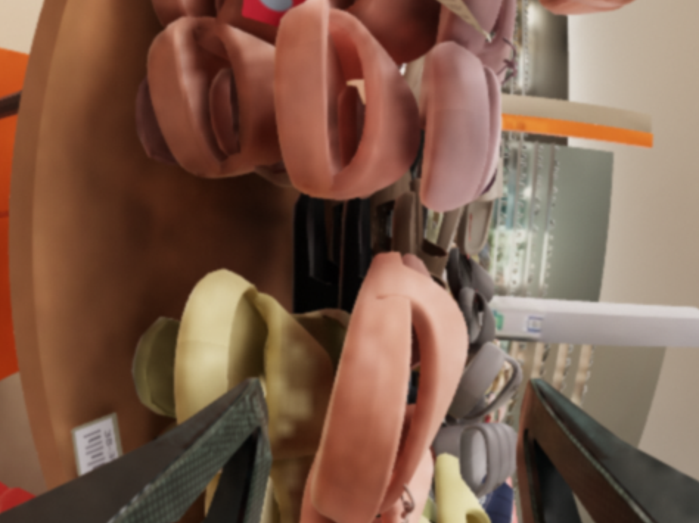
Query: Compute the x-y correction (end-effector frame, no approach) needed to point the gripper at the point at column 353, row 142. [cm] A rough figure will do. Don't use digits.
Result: Left: two centimetres; up: three centimetres.
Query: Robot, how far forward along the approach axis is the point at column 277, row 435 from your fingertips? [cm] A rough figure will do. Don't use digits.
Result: Seven centimetres.
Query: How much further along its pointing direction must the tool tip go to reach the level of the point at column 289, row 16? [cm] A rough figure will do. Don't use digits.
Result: Twelve centimetres.
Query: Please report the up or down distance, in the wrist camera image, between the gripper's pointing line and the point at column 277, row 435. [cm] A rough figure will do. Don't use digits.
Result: Down: ten centimetres.
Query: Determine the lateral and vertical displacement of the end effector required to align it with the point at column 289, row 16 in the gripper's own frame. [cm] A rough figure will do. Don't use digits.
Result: Left: five centimetres; up: ten centimetres.
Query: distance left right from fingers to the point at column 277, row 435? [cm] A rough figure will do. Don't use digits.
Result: Left: six centimetres.
